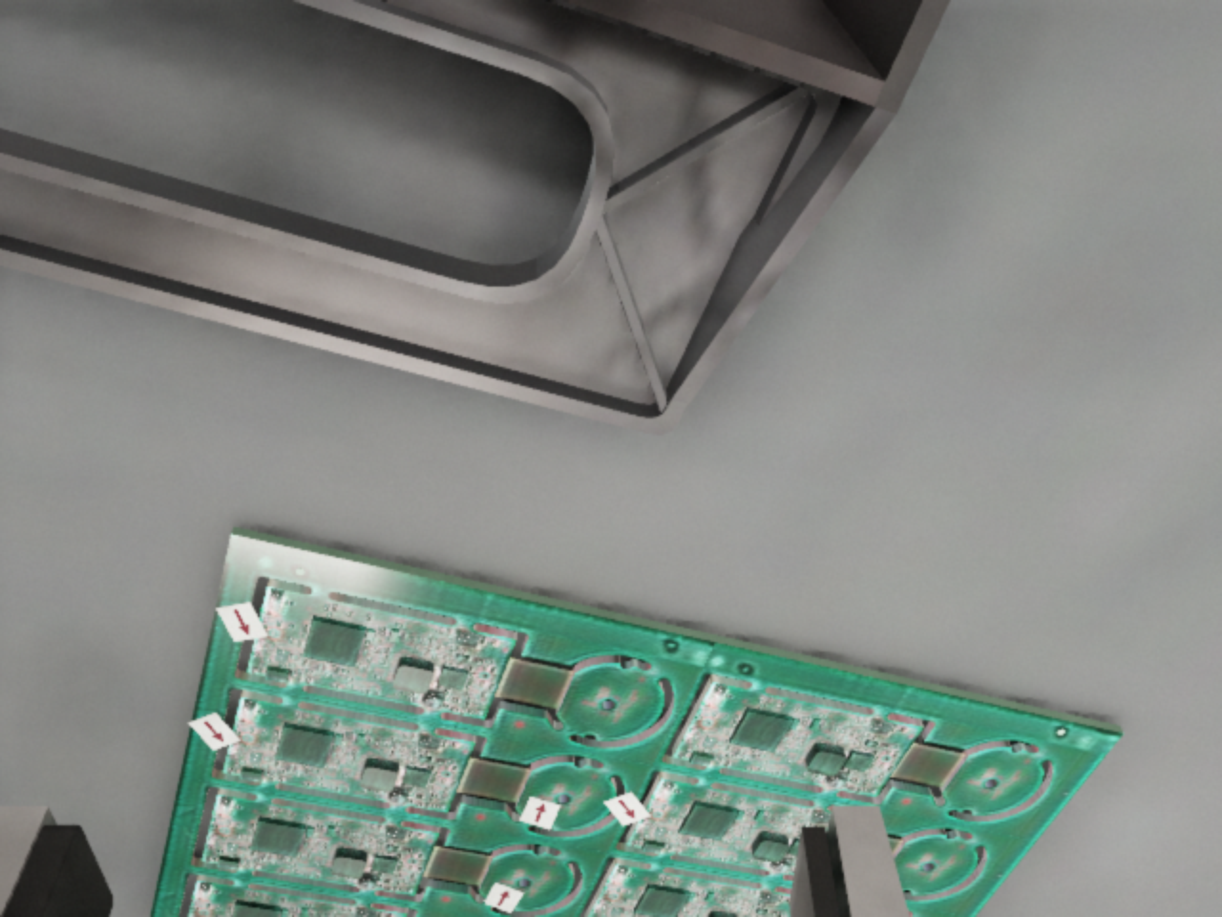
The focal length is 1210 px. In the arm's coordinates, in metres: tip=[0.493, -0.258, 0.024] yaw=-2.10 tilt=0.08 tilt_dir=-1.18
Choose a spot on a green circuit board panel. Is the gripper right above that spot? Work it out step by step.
Green circuit board panel: at (354, 688)
Spot straight below the gripper: (472, 491)
Gap right in the picture ≈ -0.018 m
Gap up in the picture ≈ -0.033 m
Picture right, in the arm's axes = (cos(yaw), sin(yaw)) = (cos(-2.10), sin(-2.10)) = (-0.505, -0.863)
Picture up, in the arm's axes = (-sin(yaw), cos(yaw)) = (0.863, -0.505)
Move = gap right × picture right + gap up × picture up = -0.018 × (-0.505, -0.863) + (-0.033) × (0.863, -0.505) = (-0.019, 0.032) m
Target = tip + move = (0.493, -0.258) + (-0.019, 0.032) = (0.474, -0.226) m
Distance to move = √((-0.019)² + 0.032²) = 0.037 m
Lined up (within 0.02 m)? 0.037 ≥ 0.02, so no
